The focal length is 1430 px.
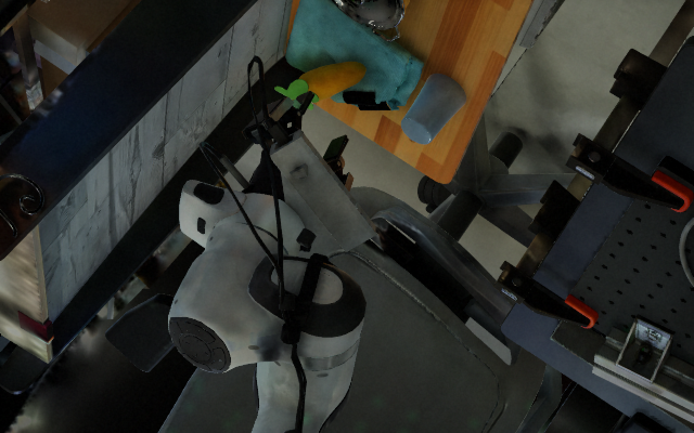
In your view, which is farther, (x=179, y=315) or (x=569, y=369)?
(x=569, y=369)

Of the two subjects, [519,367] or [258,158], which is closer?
[519,367]

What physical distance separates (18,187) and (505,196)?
4.502 ft

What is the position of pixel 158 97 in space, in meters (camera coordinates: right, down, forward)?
(-0.165, -0.104, 1.258)

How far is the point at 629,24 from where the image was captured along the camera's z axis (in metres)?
2.200

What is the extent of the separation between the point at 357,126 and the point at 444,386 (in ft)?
1.795

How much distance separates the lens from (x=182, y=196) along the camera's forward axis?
1434mm

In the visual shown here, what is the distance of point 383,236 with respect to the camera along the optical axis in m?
2.250

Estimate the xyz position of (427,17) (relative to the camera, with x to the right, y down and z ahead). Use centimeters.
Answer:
(8.3, -20.5, 147.5)

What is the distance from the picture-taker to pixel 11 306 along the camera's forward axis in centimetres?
139.0

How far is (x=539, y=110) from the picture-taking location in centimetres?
250.1

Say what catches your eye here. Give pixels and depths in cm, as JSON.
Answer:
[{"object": "light blue cup", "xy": [429, 122], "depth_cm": 151.0}, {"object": "grey cable", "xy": [686, 267], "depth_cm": 127.2}, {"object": "plush toy", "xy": [336, 80], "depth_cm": 159.6}]

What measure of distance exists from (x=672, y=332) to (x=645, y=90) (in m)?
0.266

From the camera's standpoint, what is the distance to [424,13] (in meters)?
1.472

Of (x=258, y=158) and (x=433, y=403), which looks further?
(x=258, y=158)

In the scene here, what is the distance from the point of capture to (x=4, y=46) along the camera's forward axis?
132.50 inches

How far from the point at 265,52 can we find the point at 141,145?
25.4 cm

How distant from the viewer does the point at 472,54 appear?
4.854 feet
